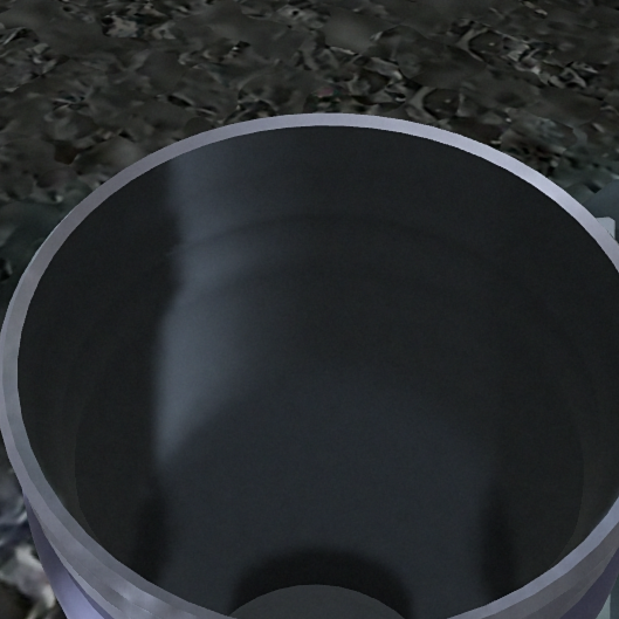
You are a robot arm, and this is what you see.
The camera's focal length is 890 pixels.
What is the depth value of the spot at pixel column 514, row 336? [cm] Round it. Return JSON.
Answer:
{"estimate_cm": 12}
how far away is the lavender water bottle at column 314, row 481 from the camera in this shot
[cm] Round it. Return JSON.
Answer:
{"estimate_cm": 17}
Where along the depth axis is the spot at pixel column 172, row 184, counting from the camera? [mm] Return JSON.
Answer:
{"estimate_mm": 105}
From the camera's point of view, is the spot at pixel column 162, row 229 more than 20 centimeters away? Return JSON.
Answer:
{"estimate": false}
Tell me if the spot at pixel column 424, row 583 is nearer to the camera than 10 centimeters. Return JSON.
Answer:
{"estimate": false}
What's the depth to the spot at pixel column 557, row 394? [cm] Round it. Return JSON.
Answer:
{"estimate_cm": 11}
